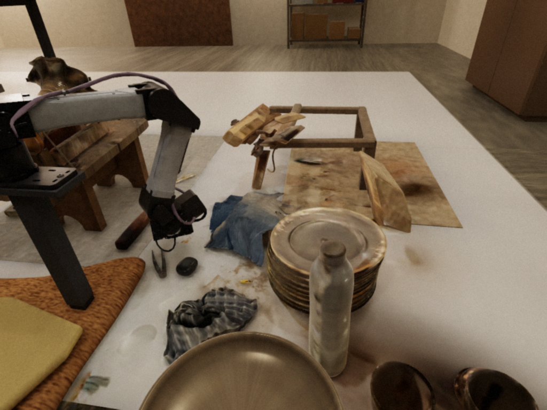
Is it more than 2000 millimeters from the camera to the spot at [383, 357]? Yes or no?
Answer:
No.
Calculate the distance from the blue denim cloth near [257, 209] to the spot at [287, 259]. Report lengths in millimetres. Just the number.
Answer:
341
The spot at [437, 204] and the cloudy bottle near [336, 291]: distance? Report lengths in millimetres. Just the number.
Answer:
841
